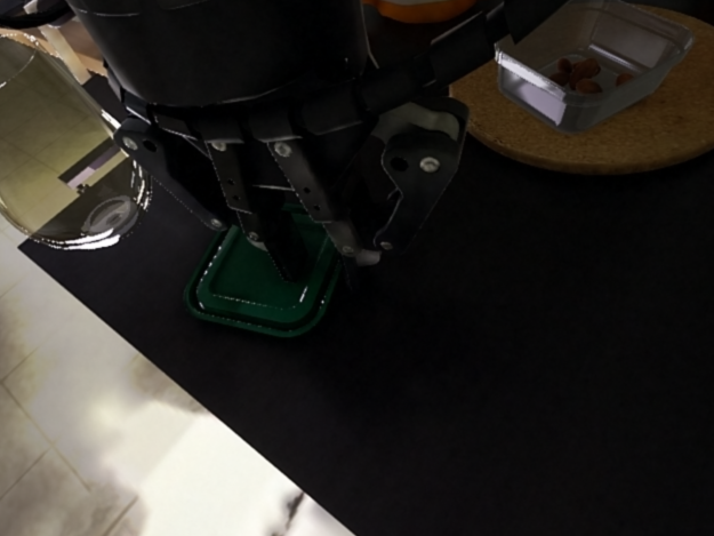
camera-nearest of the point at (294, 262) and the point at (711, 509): point at (711, 509)
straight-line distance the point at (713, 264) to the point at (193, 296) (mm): 275
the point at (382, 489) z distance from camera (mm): 162
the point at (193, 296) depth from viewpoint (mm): 235
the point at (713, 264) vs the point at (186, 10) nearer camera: point at (186, 10)
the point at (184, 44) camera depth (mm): 92
